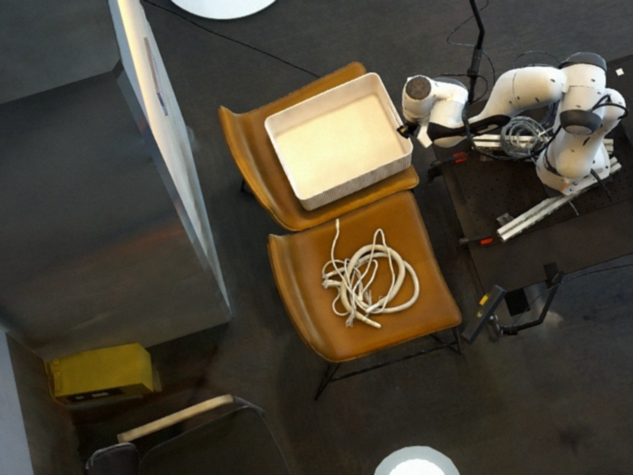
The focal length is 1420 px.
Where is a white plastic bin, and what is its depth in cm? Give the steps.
Location: (341, 162)
Endpoints: (282, 167), (398, 115)
Size in pixels = √((398 - 282)² + (167 - 115)²) = 127 px
Physical size ≈ 40.0 cm
Distance = focal length × physical size / size in pixels = 1420 × 40.0 / 127 = 447.2 cm
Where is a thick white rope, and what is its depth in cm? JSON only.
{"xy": [393, 252], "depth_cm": 434.7}
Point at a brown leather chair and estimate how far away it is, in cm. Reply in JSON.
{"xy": [329, 332], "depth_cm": 428.7}
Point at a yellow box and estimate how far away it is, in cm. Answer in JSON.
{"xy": [80, 372], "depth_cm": 473.6}
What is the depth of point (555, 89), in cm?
363.3
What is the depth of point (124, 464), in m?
4.240
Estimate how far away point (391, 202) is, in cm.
437.6
